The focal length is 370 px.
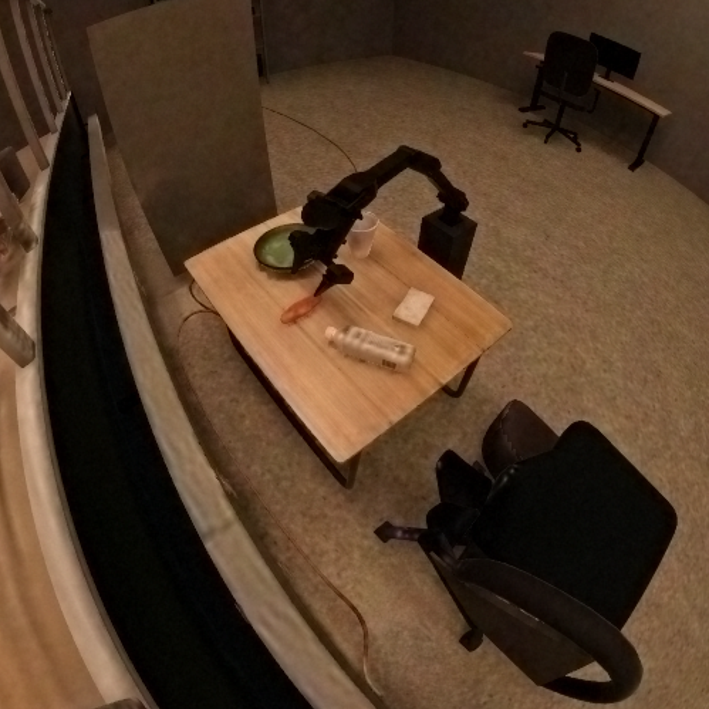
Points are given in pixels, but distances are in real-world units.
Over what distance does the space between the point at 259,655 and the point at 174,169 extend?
60.58 inches

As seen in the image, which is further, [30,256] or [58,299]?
[58,299]

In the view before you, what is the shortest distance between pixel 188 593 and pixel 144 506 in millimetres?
220

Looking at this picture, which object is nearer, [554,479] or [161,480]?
[554,479]

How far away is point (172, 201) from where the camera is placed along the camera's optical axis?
120.9 centimetres

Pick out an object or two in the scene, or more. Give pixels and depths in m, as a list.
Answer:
- rectangular block (417,313): 0.922 m
- office chair (580,516): 0.662 m
- bottle (368,344): 0.818 m

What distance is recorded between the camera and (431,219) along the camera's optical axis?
118.5cm

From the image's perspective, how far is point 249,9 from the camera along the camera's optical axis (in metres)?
0.817

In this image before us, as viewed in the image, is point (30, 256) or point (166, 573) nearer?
point (166, 573)

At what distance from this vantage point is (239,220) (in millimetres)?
1472

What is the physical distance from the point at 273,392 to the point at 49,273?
33.23 inches

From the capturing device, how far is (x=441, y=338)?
901 millimetres

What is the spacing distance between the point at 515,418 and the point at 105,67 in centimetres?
168.0

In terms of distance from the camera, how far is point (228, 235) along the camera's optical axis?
4.888 ft

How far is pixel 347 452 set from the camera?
73.9 centimetres

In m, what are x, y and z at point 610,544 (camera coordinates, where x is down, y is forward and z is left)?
(0.428, 0.618, -0.573)

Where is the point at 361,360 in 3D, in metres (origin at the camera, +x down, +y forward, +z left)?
(0.013, 0.864, -0.017)

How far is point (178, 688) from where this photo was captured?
334 millimetres
